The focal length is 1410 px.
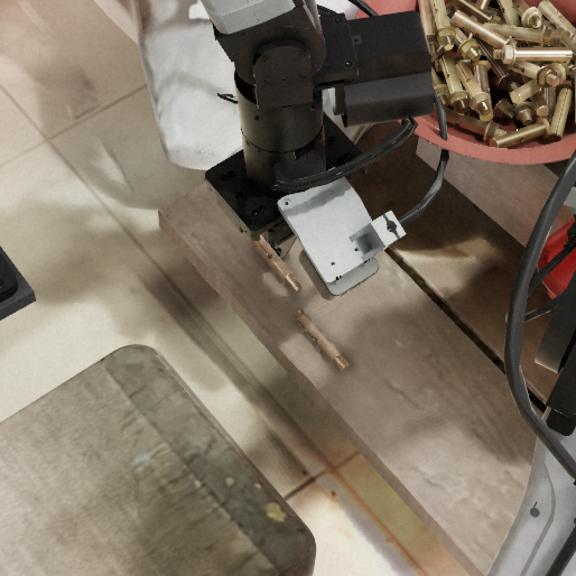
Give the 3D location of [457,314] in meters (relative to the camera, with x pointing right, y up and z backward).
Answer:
(0.132, -0.020, -1.095)

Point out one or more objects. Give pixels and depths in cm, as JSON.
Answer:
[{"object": "brass anchor bolt", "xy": [511, 139], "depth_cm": 103.3}]

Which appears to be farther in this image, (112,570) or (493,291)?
(493,291)

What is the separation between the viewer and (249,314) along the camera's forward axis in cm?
108.8

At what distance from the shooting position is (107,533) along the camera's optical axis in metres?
0.873

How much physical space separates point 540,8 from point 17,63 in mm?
501

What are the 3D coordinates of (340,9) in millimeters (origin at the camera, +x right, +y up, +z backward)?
(42, 222, -1124)

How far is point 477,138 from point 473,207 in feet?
0.363

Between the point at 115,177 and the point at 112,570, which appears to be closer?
the point at 112,570

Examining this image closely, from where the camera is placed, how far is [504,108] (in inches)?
41.40

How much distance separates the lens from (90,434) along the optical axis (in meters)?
0.910

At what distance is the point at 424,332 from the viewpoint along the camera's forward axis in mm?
1085

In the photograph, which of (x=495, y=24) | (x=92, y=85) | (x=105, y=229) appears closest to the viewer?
(x=495, y=24)

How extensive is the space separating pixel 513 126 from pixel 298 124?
215mm

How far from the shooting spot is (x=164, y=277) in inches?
47.13

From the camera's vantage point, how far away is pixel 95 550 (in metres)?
0.867

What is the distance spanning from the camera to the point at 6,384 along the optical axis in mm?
1135

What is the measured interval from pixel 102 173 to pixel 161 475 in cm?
43.0
